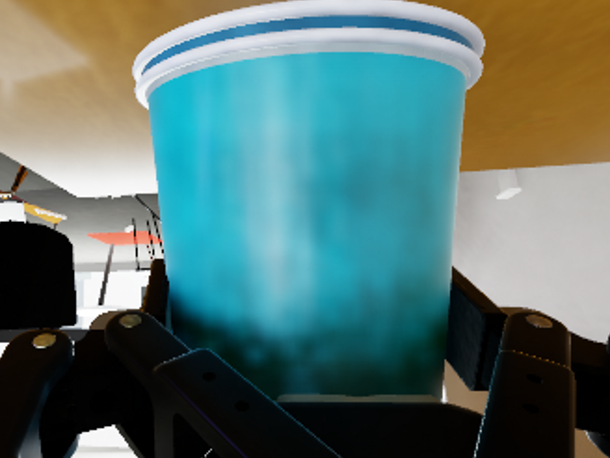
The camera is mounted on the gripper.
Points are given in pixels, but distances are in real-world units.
[INFO] the spot at (406, 267) → the spot at (62, 431) length: 3 inches
[INFO] distance camera to the spot at (4, 432): 3 inches
[INFO] camera depth of the spot at (201, 363): 4 inches
[INFO] camera depth of the spot at (58, 121): 9 inches
[INFO] estimated depth of the spot at (127, 108): 8 inches
[INFO] which farther the spot at (406, 267) or the spot at (503, 28): the spot at (503, 28)
[INFO] camera depth of the spot at (62, 431): 4 inches
